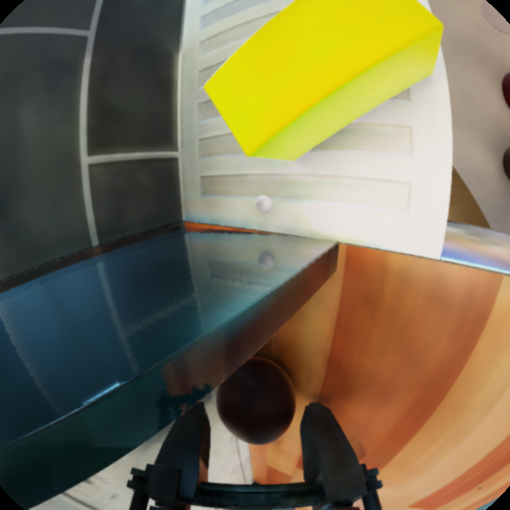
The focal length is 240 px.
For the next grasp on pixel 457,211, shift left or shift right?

right

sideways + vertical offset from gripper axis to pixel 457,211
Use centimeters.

right: 13.3 cm, up: 9.6 cm

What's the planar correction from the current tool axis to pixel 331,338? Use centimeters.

right: 3.2 cm, up: 4.4 cm

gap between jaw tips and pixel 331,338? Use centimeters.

5.5 cm

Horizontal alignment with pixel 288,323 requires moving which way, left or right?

right

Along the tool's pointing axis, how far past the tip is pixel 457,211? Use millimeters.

52 mm

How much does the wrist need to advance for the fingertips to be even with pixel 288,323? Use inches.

0.8 in

